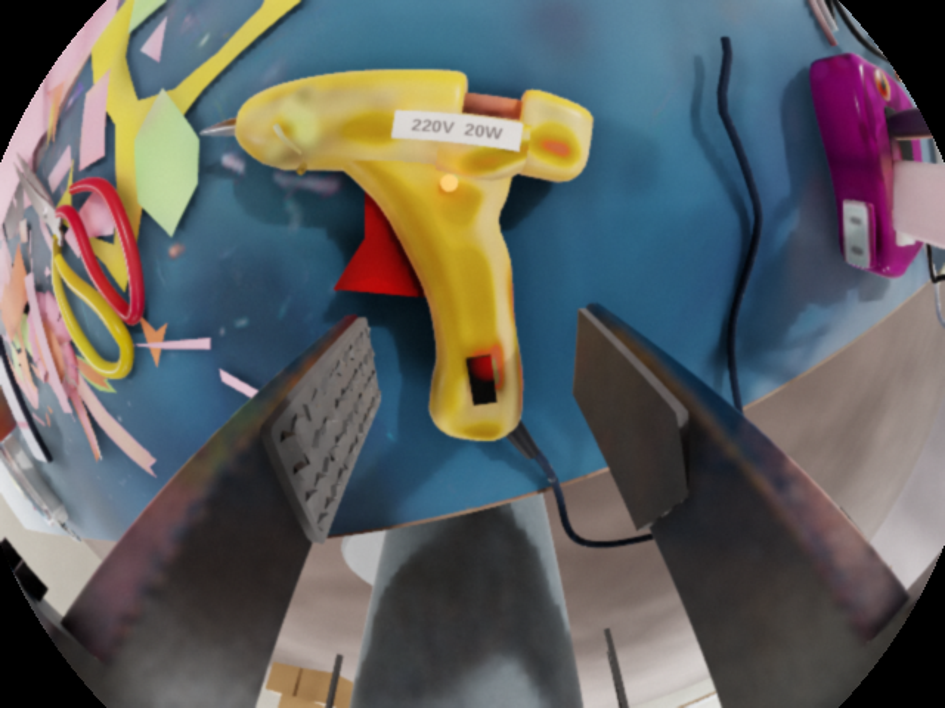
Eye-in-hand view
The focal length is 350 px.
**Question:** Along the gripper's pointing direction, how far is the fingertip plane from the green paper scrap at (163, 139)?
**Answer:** The fingertips would draw level with the green paper scrap at (163, 139) after a forward move of 0.027m.

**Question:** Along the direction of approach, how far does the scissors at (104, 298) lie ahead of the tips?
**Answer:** Measured along the approach axis, the fingertips are short of the scissors at (104, 298) by 0.021m.

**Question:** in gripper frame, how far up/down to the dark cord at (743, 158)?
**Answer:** The TCP, moving up or down in the gripper's own frame to center on the dark cord at (743, 158), needs to go 0.066m up.

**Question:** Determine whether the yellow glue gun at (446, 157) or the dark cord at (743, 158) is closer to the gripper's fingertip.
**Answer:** Of the two candidates, the yellow glue gun at (446, 157) and the dark cord at (743, 158), the one nearest the TCP is the yellow glue gun.

